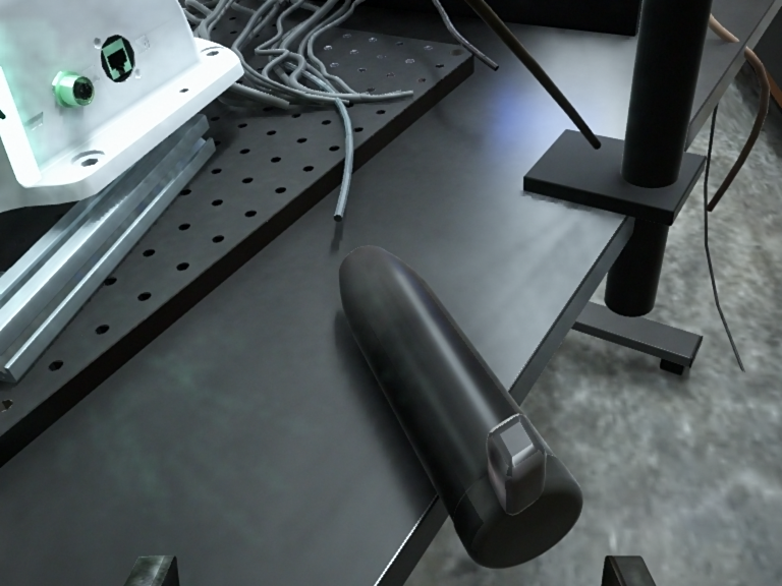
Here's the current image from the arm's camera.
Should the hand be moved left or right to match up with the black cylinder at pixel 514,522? Relative to my fingers, the black cylinder is on my right.
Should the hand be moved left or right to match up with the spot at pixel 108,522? Relative to my fingers, the spot at pixel 108,522 is on my left.
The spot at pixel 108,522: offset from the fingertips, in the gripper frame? In the gripper frame, the offset from the fingertips to the spot at pixel 108,522 is 0.103 m left, 0.062 m down and 0.092 m forward.
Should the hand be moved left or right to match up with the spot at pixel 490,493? Relative to my fingers, the spot at pixel 490,493 is on my right.
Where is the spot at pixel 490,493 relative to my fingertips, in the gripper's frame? In the end effector's own frame, reaching the spot at pixel 490,493 takes a move of 0.030 m right, 0.021 m down and 0.052 m forward.
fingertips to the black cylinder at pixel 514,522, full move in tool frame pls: In gripper coordinates, the offset from the fingertips to the black cylinder at pixel 514,522 is 0.037 m right, 0.030 m down and 0.050 m forward.
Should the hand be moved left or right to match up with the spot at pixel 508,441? Relative to my fingers, the spot at pixel 508,441 is on my right.
